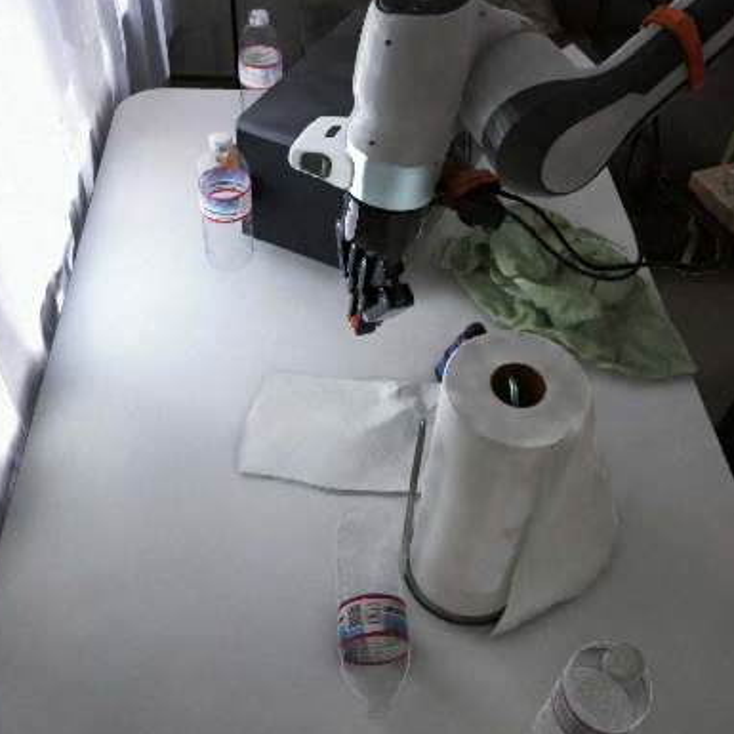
Which is at a greater distance from the camera, the white paper towel roll at column 492, row 527 or the white paper towel sheet at column 330, row 418?
the white paper towel sheet
Where along the depth axis is the clear plastic bottle at column 374, row 618, counting from the camera?
around 756 mm
At what distance from the camera does the spot at pixel column 595, row 214 appear?
around 1254 mm
